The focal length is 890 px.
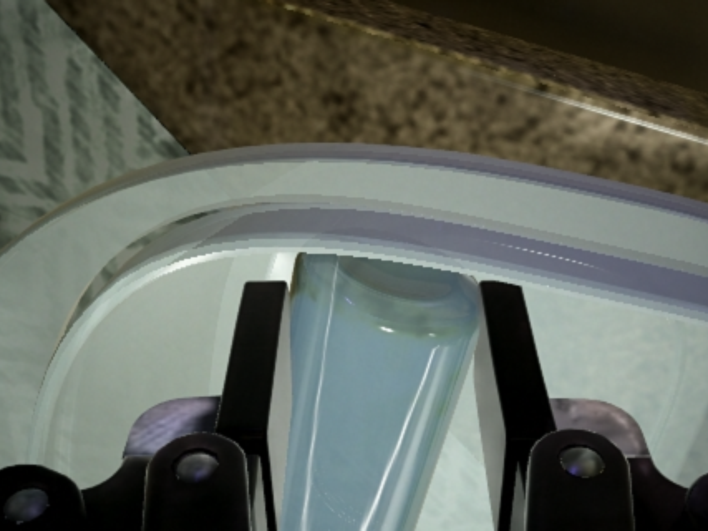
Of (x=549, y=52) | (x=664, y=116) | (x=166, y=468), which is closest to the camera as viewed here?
(x=166, y=468)

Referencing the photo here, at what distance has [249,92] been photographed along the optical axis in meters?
0.20

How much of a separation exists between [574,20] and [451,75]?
0.20m

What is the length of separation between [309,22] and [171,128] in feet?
0.14

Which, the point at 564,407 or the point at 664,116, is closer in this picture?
the point at 564,407

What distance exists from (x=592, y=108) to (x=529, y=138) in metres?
0.01

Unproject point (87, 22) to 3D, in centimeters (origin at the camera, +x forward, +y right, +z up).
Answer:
(19.8, -5.9, 5.4)

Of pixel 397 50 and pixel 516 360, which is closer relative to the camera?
pixel 516 360

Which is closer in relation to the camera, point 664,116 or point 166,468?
point 166,468

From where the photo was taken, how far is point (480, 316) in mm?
141

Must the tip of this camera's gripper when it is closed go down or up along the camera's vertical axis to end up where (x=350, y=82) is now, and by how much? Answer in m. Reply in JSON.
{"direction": "up", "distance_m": 0.049}

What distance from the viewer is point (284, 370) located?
137 millimetres

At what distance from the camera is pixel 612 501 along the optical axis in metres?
0.10

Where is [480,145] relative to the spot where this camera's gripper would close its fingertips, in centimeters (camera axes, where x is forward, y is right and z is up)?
(4.2, 2.3, 3.5)

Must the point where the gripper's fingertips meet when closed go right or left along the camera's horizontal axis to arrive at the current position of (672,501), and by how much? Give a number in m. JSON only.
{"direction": "right", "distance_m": 0.034}

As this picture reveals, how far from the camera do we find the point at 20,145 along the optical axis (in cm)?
21.4

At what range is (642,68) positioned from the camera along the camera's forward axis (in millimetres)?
321

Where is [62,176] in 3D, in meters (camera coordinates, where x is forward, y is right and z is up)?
(0.215, -0.070, 0.021)

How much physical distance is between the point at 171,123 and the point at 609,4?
0.918ft

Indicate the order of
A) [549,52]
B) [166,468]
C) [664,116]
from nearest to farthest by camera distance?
[166,468]
[664,116]
[549,52]

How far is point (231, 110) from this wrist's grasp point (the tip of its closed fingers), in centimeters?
7.4

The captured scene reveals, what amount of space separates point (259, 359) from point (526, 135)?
0.09 metres

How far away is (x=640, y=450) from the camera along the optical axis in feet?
0.37

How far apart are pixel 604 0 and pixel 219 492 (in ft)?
1.23

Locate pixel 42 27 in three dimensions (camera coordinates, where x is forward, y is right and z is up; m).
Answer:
(0.199, -0.069, 0.053)

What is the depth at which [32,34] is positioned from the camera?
0.20 m

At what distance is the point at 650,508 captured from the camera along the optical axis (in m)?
0.11
